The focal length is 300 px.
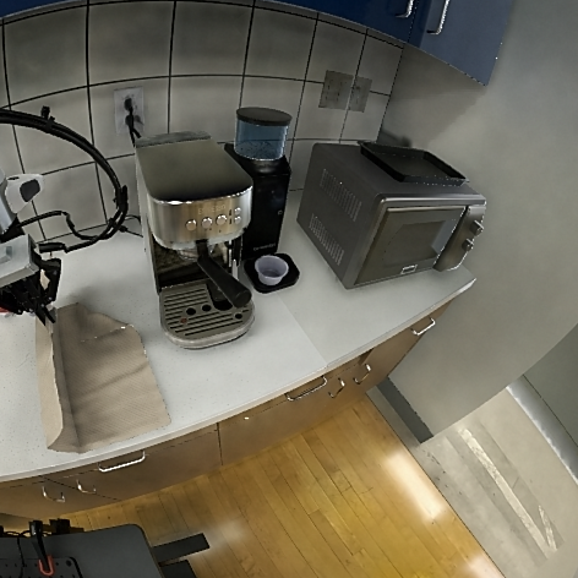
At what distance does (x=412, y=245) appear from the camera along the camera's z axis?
68.1 cm

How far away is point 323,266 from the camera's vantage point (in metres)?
0.78

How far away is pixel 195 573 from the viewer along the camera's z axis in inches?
29.63

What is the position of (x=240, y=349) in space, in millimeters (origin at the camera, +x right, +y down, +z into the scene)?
(-93, 118, 569)

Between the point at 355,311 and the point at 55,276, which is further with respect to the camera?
the point at 355,311

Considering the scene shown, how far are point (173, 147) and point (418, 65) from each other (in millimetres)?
902

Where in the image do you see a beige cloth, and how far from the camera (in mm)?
[88,372], 455 mm

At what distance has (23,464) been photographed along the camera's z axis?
0.30 meters

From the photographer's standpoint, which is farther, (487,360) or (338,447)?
(338,447)

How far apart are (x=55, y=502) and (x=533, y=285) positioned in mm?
1618

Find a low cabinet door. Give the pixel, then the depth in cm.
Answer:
[189,463], 76.3 cm

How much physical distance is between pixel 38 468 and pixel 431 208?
3.058 feet

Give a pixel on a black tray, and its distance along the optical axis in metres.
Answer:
(414, 161), 0.760 metres

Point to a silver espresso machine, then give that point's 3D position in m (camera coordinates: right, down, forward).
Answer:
(190, 196), at (-0.130, -0.121, 0.366)

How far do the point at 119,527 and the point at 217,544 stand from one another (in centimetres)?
79.5

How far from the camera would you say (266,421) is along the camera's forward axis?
2.576ft

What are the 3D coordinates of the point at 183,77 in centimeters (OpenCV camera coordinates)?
(-25.9, -51.7, 57.5)

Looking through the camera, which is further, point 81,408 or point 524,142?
point 524,142

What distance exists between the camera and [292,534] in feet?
3.10

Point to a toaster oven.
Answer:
[355, 244]

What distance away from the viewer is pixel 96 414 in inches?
16.10

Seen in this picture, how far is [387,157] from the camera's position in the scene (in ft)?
2.37

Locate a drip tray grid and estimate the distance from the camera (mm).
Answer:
[203, 292], 592 mm
